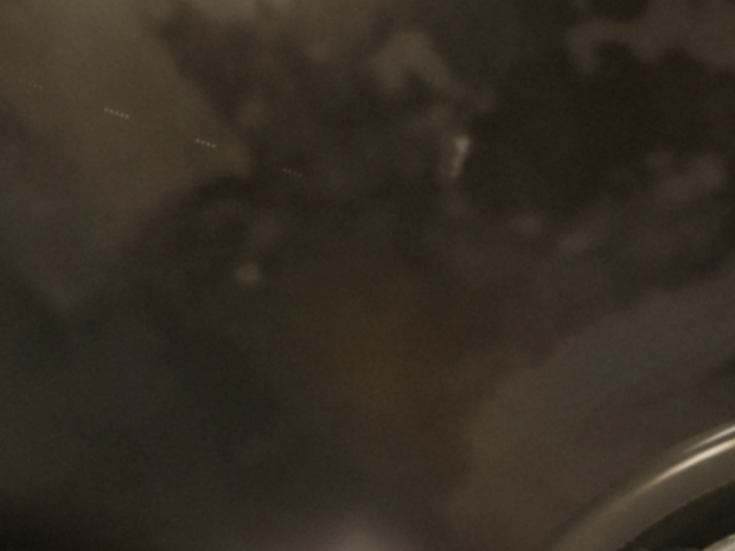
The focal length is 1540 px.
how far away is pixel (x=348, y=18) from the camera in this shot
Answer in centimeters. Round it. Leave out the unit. 32
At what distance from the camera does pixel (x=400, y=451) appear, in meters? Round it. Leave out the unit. 0.36
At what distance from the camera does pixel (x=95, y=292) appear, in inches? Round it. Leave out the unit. 14
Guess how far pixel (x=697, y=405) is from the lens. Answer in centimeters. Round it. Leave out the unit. 35
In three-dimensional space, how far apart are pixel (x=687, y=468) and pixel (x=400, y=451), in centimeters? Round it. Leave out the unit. 7
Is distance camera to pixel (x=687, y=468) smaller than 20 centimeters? No
